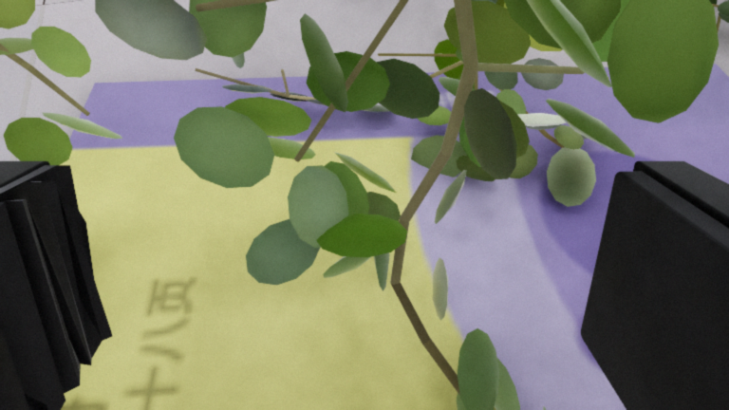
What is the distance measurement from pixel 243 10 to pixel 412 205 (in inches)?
1.67

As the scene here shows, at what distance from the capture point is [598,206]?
15.4 centimetres

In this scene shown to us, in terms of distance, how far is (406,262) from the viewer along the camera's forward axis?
0.139 meters

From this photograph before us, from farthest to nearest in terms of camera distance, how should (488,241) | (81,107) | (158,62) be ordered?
1. (158,62)
2. (488,241)
3. (81,107)

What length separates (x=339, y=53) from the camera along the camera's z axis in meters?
0.074

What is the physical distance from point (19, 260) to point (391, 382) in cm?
8.5

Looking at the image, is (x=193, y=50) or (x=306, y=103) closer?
(x=193, y=50)

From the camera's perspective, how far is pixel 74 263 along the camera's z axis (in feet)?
0.217

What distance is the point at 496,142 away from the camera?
0.226ft

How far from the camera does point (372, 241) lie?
0.247 ft

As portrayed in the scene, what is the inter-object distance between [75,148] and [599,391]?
17.4 cm

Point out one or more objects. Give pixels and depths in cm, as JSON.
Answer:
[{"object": "green potted plant", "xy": [657, 76], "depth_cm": 4.7}]

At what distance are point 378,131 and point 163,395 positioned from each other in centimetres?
10.6

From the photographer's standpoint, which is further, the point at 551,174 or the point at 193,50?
the point at 551,174

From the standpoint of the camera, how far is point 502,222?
0.149 m

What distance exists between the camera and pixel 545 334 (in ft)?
0.411

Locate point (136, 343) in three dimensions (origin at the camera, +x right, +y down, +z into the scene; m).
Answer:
(-0.057, 0.034, 0.121)

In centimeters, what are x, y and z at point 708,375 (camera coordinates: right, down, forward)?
(3.3, 1.6, 4.7)
